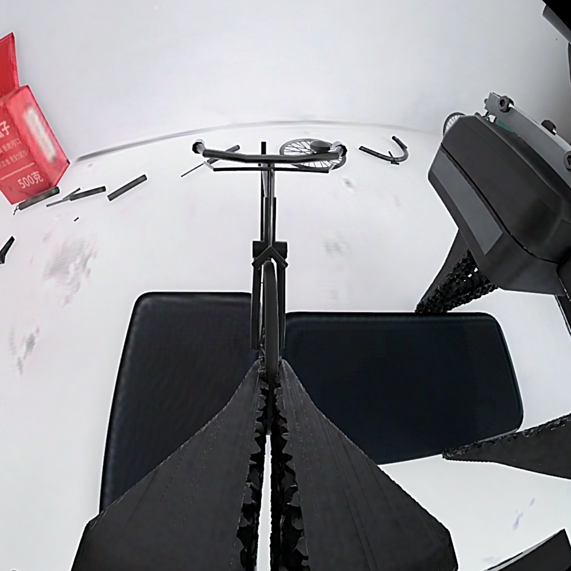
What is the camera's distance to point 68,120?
0.228 meters

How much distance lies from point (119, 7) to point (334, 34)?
22.3 cm

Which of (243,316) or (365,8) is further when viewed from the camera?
(365,8)

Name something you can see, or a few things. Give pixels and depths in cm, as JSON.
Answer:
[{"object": "red packet", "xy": [15, 114], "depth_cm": 15.7}]

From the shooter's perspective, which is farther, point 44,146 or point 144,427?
point 44,146

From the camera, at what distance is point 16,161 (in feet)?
0.627

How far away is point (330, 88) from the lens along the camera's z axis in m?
0.285

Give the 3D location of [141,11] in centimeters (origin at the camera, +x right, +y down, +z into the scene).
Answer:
(-12.7, -27.1, 15.9)

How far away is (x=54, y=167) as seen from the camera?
0.235m

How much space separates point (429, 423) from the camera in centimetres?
11.6

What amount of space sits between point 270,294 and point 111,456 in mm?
109

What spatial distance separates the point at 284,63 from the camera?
24.7 centimetres

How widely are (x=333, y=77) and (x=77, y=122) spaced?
0.306 meters

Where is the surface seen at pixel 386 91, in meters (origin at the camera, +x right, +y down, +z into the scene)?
(0.135, -0.247, 0.292)

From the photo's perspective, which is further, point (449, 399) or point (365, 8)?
point (365, 8)

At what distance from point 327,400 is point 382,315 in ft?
0.186

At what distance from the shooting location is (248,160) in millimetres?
86

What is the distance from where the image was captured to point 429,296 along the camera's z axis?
143 millimetres
